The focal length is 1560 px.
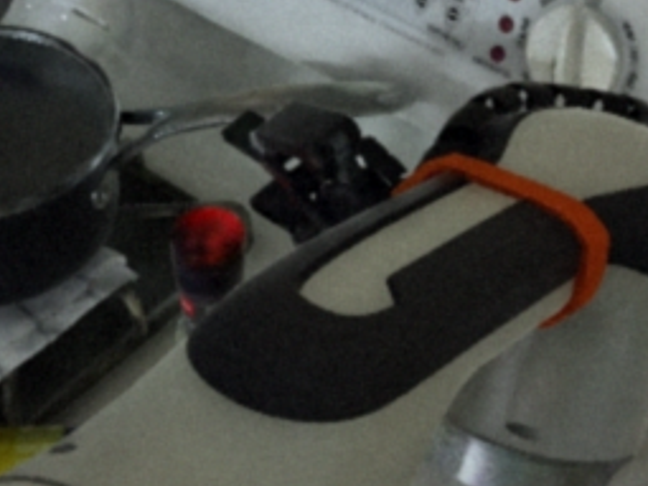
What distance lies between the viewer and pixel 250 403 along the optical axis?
0.41 metres

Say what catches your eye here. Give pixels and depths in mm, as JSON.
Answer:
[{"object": "black saucepan", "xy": [44, 230], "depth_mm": 866}]

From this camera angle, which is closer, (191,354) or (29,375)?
(191,354)

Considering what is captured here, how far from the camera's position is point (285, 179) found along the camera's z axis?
2.580 feet

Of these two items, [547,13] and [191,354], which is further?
[547,13]

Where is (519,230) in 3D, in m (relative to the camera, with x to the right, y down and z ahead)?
(0.062, -0.004, 0.492)

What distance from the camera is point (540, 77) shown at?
0.82 metres

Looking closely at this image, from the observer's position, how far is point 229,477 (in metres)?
0.40

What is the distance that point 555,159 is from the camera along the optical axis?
0.54 metres

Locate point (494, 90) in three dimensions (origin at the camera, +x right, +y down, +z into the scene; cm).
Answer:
(6.3, -5.6, 57.8)

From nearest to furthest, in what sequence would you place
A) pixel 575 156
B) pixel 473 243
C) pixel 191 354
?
pixel 191 354
pixel 473 243
pixel 575 156

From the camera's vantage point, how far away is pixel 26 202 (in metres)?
0.84

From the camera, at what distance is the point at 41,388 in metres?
0.94

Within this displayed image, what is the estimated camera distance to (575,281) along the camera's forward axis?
19.91 inches

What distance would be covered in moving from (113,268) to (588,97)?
1.312ft

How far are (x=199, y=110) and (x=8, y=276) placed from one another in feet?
0.47

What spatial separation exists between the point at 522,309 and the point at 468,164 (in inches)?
2.74

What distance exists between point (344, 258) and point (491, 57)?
1.331 ft
